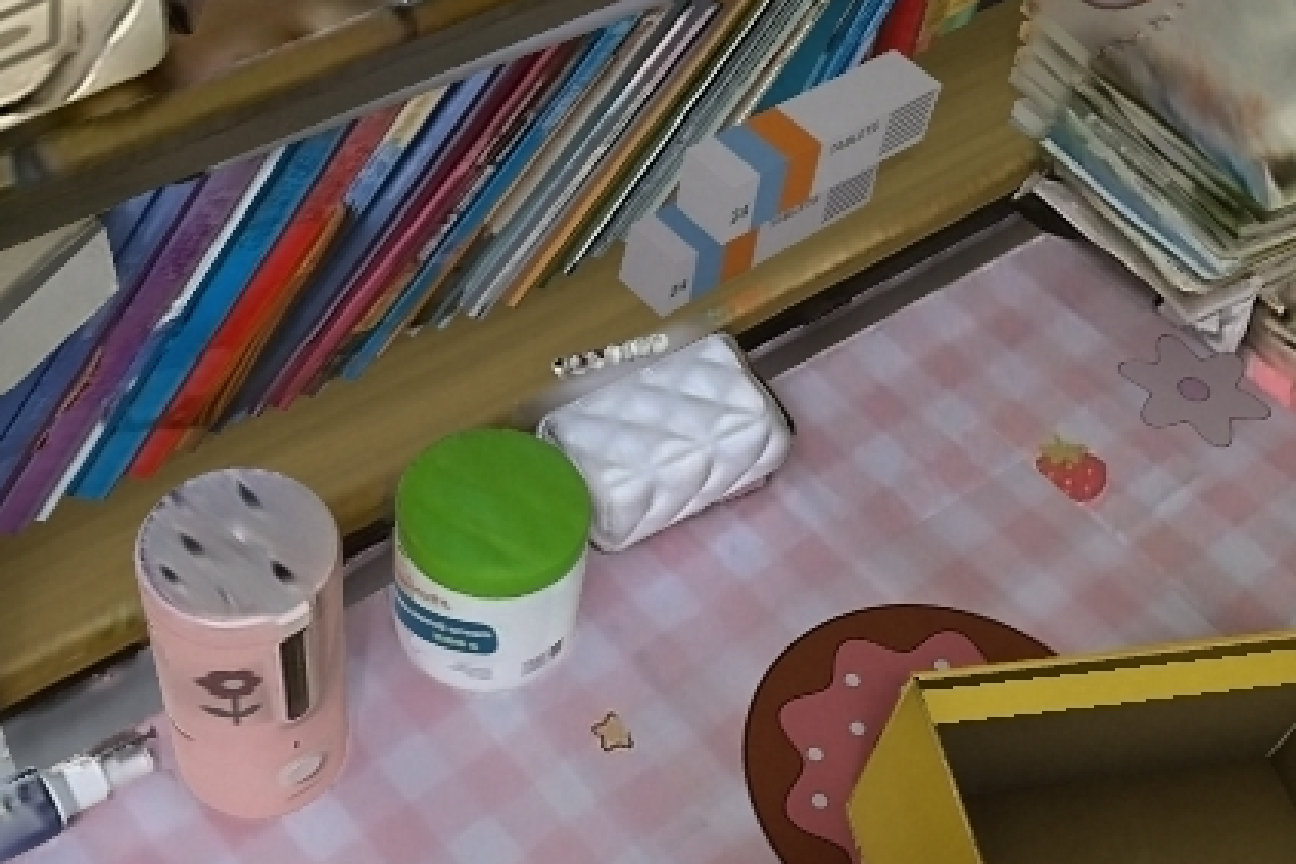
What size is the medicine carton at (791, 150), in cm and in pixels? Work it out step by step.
Real size ≈ 16.2 cm
Endpoints: (680, 209), (933, 76)
Size in pixels = √((933 - 680)² + (209 - 76)²) = 286 px
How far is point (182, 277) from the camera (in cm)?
74.2
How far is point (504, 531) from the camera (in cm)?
73.9
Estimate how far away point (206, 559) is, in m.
0.647
